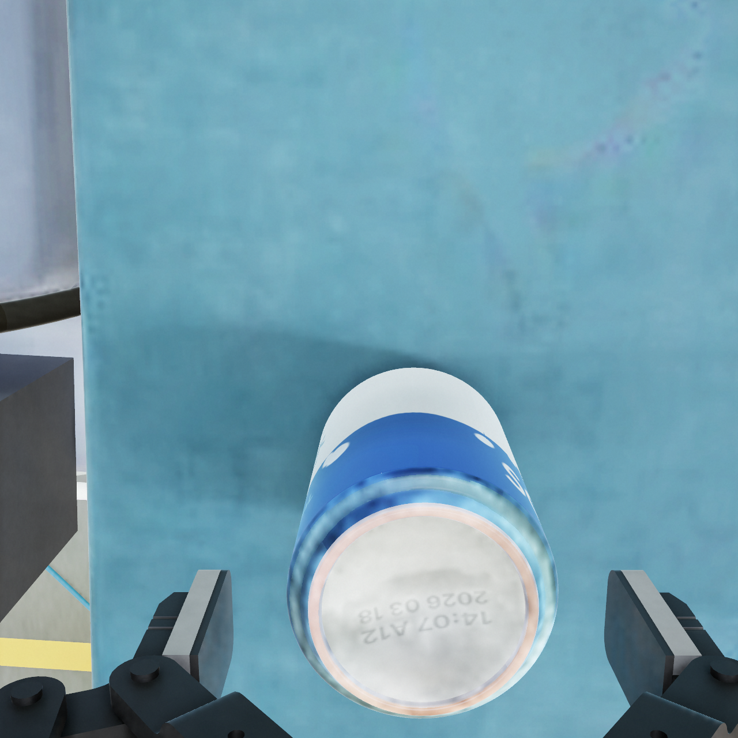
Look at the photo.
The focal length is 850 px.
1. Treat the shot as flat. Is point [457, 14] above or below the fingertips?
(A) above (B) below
(A)
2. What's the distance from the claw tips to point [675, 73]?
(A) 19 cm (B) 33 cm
(A)
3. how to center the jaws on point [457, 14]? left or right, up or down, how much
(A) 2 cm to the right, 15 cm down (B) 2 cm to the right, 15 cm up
(B)
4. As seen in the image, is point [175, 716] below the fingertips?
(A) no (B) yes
(B)
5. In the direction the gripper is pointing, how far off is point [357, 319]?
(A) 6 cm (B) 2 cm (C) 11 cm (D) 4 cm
(C)
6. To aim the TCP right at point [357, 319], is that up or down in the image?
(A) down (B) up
(B)
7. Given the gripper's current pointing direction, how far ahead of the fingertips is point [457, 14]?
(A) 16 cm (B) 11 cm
(B)
